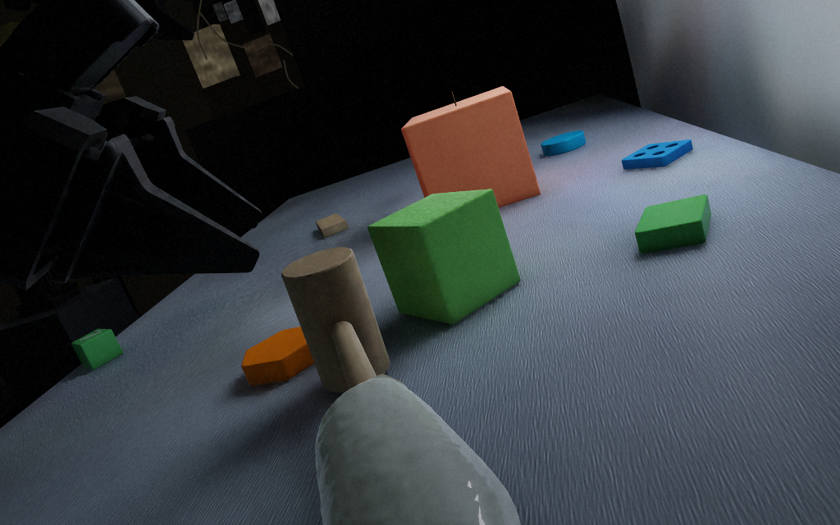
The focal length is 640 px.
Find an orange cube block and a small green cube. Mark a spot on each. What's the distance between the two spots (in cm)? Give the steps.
Orange cube block: at (461, 160), depth ≈ 57.6 cm
Small green cube: at (105, 346), depth ≈ 53.7 cm
Offset in the image plane ≈ 34.5 cm
Depth offset = 57.6 − 53.7 = 3.9 cm
Total distance = √(offset in the image plane² + depth offset²) = √(34.5² + 3.9²) = 34.7 cm
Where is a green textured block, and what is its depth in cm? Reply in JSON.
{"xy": [442, 262], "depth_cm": 35.8}
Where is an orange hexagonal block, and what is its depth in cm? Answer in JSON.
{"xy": [294, 354], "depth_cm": 37.2}
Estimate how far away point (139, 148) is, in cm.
35.5
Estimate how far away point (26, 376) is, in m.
0.913
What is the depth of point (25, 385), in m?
0.919
